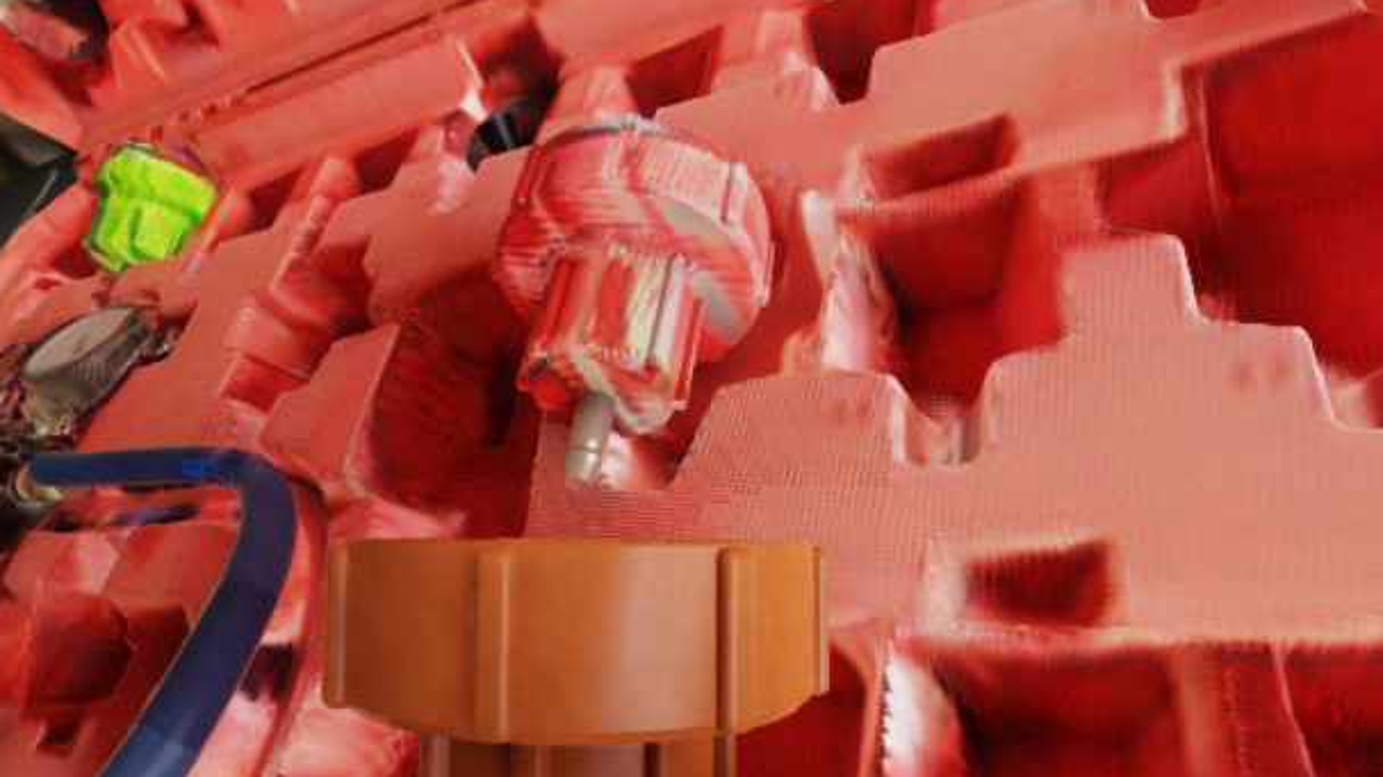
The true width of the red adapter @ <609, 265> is 0.06 metres.
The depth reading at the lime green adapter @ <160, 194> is 0.36 metres.
